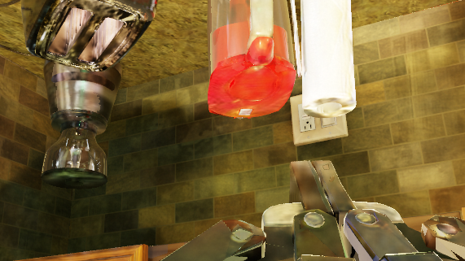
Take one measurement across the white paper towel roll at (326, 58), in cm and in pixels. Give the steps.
Physical size ≈ 8.4 cm
Edges: (302, 59), (353, 58)
Size in the image = √((353 − 302)² + (59 − 58)²) = 51 px
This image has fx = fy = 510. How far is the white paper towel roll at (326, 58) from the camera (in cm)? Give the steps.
Depth = focal length × physical size / size in the image = 510 × 8.4 / 51 = 84.0 cm
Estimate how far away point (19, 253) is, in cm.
112.1
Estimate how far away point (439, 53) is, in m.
1.03
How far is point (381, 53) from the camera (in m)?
1.08
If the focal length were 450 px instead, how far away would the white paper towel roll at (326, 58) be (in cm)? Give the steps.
Depth = focal length × physical size / size in the image = 450 × 8.4 / 51 = 74.1 cm
